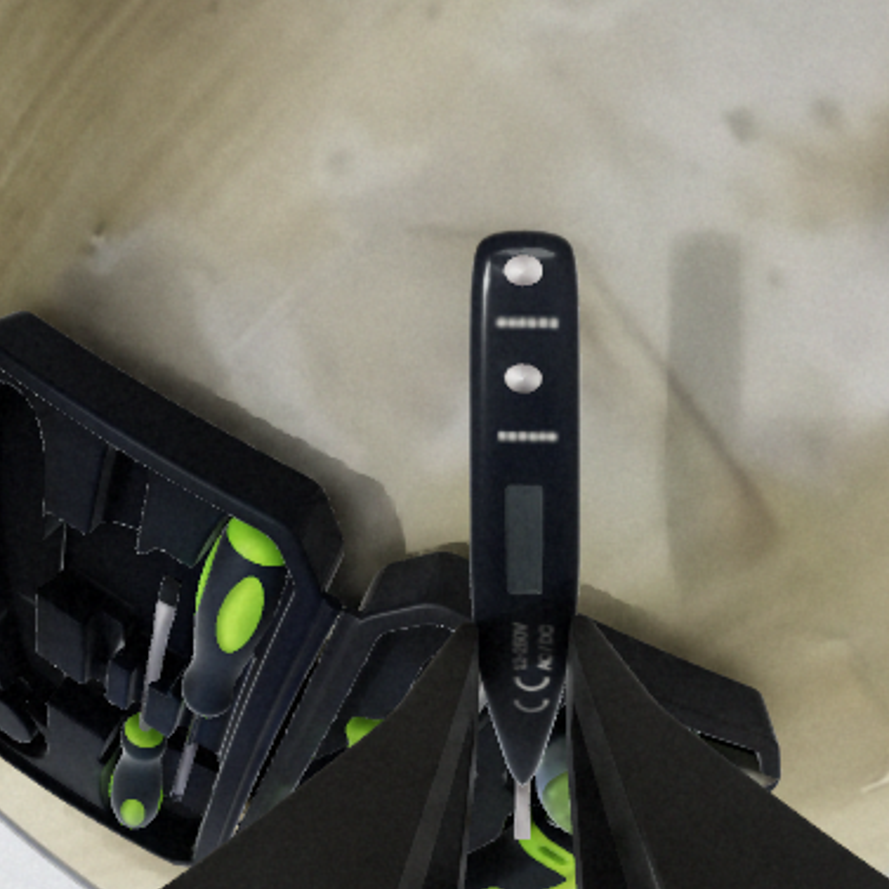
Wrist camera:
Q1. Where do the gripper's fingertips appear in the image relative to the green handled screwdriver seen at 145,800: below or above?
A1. Above

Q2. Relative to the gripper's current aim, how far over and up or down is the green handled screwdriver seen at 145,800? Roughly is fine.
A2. Left 17 centimeters; down 17 centimeters

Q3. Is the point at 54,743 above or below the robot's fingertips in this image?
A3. Below

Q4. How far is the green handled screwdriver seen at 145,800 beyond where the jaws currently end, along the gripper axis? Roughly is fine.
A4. 6 centimeters

